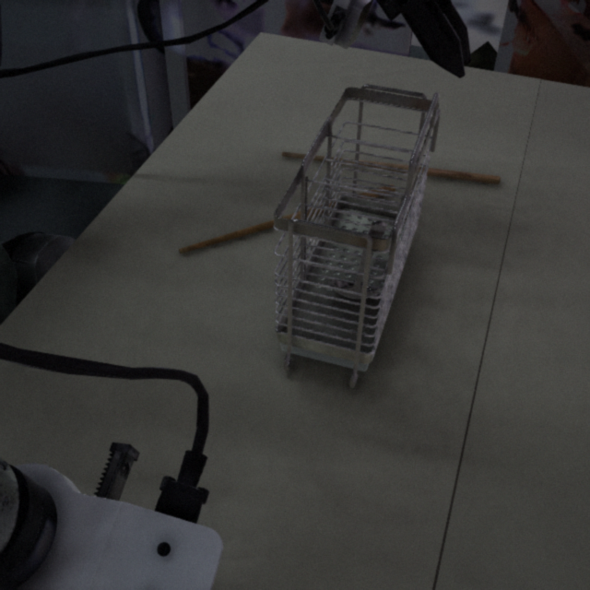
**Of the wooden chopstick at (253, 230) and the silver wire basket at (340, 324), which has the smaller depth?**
The silver wire basket

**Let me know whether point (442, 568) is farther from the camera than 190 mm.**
Yes

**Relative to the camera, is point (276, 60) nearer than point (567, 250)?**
No

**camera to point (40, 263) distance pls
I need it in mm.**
827 mm

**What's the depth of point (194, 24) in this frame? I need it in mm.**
1894 mm

